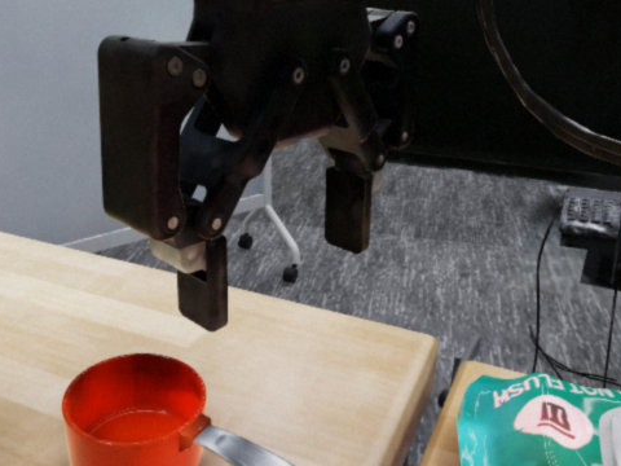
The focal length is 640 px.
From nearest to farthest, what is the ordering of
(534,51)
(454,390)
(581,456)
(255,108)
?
(255,108)
(581,456)
(454,390)
(534,51)

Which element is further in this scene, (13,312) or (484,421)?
(13,312)

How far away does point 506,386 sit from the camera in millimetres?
292

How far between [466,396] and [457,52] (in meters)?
0.911

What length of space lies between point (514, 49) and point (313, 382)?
2.875 ft

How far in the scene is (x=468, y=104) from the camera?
3.684ft

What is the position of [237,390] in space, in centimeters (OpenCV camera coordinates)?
(-3.9, 8.3, 33.8)

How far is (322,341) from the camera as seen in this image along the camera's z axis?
1.252ft

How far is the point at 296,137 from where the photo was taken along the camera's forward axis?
23.6cm

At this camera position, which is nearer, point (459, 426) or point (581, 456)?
point (581, 456)

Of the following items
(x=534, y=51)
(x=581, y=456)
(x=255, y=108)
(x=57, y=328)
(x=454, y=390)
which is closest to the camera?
(x=255, y=108)

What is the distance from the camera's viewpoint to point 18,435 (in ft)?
0.990

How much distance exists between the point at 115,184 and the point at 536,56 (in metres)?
0.993

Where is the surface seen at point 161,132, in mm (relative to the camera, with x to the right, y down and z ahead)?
(-43, -29, 183)

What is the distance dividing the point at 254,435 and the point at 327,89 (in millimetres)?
169

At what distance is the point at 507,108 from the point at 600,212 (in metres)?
0.248

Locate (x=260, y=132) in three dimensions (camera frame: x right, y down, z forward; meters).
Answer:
(-0.016, -0.033, 0.210)

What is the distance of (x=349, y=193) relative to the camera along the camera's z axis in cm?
28.8

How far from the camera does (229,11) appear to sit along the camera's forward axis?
19.6 centimetres

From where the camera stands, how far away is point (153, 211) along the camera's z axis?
18.9 centimetres

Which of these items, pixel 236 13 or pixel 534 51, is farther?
pixel 534 51

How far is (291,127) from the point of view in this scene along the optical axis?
9.09 inches

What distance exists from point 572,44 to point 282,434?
922 mm
